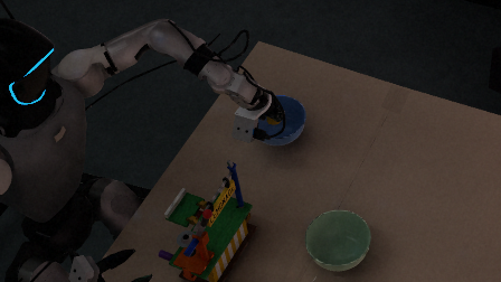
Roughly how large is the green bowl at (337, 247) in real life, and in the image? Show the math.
True span ~ 13.3 cm
Opposite edges: (304, 240), (370, 240)
Span in pixels = 370 - 304 = 66 px
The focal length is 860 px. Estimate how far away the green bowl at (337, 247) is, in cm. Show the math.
Depth = focal length * true span / span in pixels = 860 * 13.3 / 66 = 173.3 cm
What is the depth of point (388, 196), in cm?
182.9
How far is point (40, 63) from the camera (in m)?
1.481
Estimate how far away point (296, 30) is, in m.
3.340
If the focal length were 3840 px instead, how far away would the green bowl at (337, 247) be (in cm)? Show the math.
Depth = focal length * true span / span in pixels = 3840 * 13.3 / 66 = 773.8 cm
